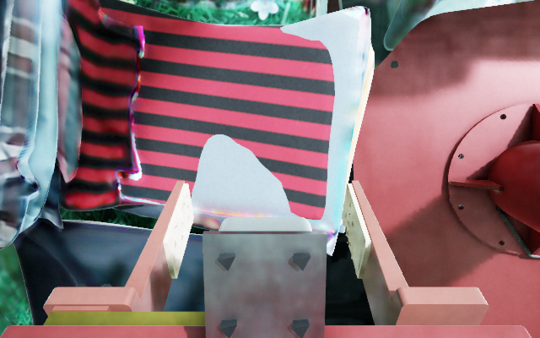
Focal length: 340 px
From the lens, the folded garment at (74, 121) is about 32.9 centimetres away.
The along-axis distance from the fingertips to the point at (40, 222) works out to 14.4 centimetres.
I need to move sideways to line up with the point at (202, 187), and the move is 6.6 centimetres left.
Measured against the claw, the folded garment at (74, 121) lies left.
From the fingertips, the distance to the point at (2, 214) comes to 28.1 centimetres.
